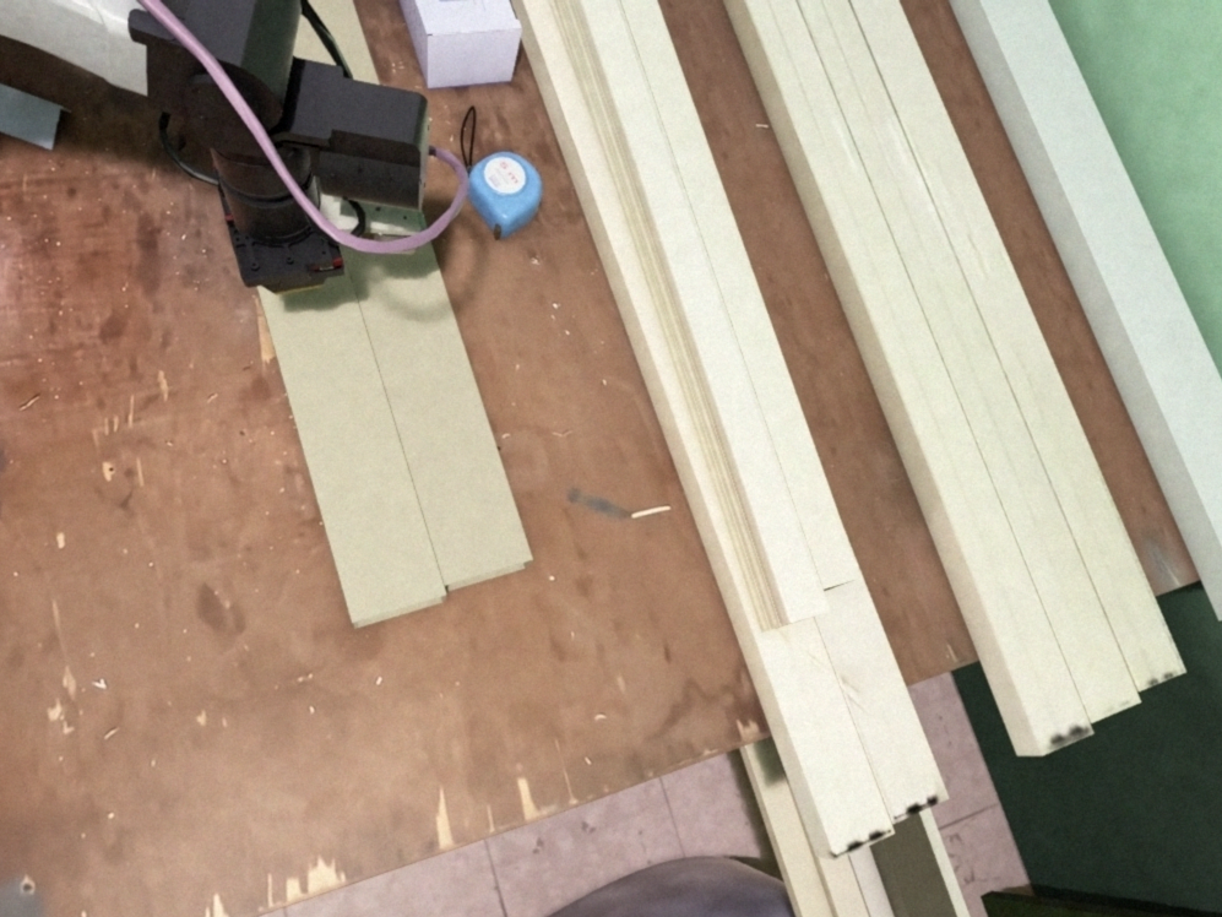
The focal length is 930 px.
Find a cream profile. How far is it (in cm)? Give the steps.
Location: (340, 464)
Endpoints: (302, 450), (394, 423)
Size in pixels = √((394 − 302)² + (450 − 423)²) = 96 px
Actual size ≈ 7.6 cm
Depth = focal length × actual size / size in pixels = 930 × 7.6 / 96 = 73.6 cm
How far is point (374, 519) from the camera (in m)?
0.76
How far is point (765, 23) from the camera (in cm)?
101.1
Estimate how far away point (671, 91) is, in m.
0.87
